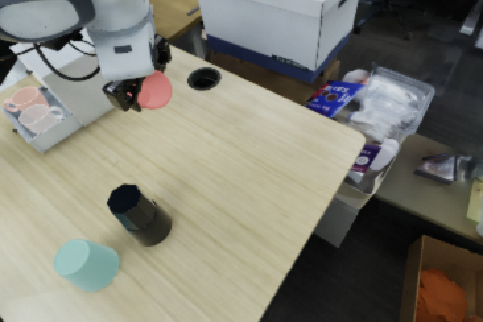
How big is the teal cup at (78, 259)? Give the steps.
Real size ~ 10.2 cm
Opposite edges: (58, 249), (113, 277)
Size in pixels = sqrt((113 - 58)**2 + (277 - 249)**2) = 62 px
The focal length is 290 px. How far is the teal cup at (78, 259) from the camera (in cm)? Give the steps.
Distance from the camera = focal length * real size / size in pixels = 290 * 10.2 / 62 = 47.7 cm
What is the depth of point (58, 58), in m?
0.631
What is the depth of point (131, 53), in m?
0.381
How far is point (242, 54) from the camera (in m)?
1.124
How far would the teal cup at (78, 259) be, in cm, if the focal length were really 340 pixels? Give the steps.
Distance from the camera = focal length * real size / size in pixels = 340 * 10.2 / 62 = 55.9 cm
